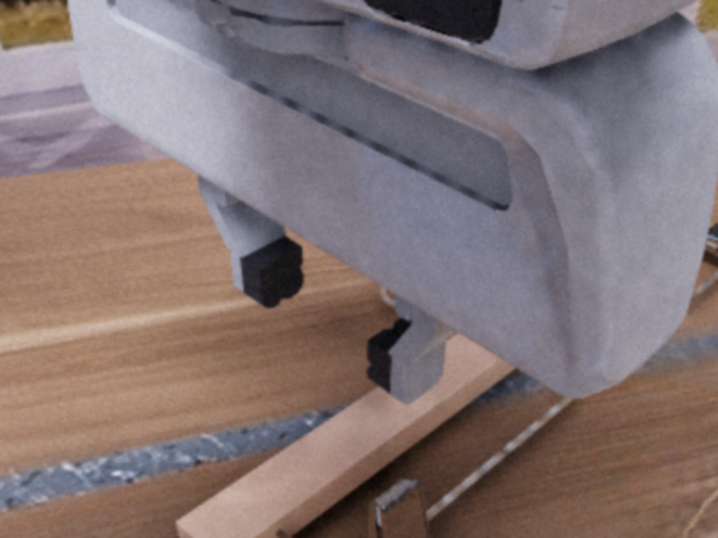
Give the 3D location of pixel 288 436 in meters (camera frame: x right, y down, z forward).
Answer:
(-0.030, 0.072, 0.384)

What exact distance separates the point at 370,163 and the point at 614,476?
221mm

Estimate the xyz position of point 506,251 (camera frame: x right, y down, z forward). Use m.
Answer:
(0.030, -0.004, 0.181)

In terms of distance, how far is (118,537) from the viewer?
343mm

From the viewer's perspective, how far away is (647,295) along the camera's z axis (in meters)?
0.174

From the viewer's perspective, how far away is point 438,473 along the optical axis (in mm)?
366

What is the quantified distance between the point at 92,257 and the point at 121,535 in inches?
7.66

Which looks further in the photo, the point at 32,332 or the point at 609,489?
the point at 32,332

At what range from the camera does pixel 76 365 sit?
1.390 feet

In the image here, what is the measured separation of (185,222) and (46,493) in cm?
20.2

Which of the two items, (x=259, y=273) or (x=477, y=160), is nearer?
(x=477, y=160)

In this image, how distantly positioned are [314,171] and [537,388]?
0.737 ft

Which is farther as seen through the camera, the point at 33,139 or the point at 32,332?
the point at 33,139

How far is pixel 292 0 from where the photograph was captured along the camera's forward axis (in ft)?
0.605

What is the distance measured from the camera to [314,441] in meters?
0.355

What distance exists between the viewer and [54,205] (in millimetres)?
540

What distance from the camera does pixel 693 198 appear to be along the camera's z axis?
17.5 centimetres
